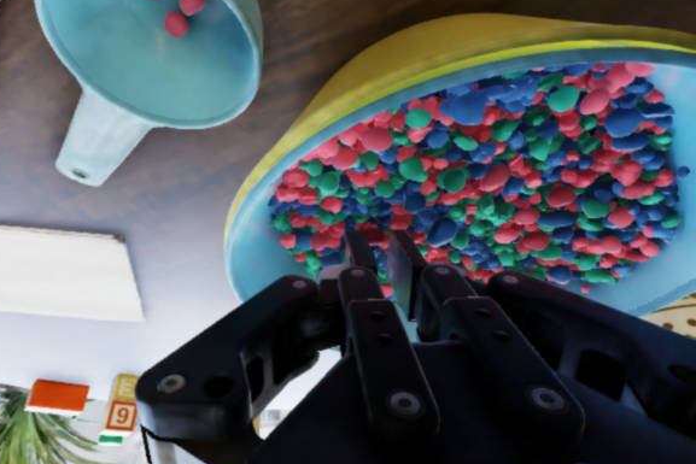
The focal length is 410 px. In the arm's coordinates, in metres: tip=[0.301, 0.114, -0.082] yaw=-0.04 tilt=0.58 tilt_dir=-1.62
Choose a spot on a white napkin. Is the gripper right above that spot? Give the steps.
White napkin: pixel (107, 286)
Going straight down, the gripper lands at: (373, 244)
Gap right in the image ~ -0.170 m
Gap up in the image ~ -0.119 m
Image right, in the arm's axes = (cos(yaw), sin(yaw)) = (cos(-0.04), sin(-0.04)) = (0.999, -0.040)
Image up, in the arm's axes = (-sin(yaw), cos(yaw)) = (0.040, 0.999)
Move = gap right * image right + gap up * image up = -0.170 * (0.999, -0.040) + (-0.119) * (0.040, 0.999) = (-0.175, -0.112) m
Target = tip + move = (0.301, 0.114) + (-0.175, -0.112) = (0.126, 0.002) m
Length of the move = sqrt((-0.175)**2 + (-0.112)**2) = 0.208 m
Lined up (within 0.02 m)? 0.208 >= 0.02, so no
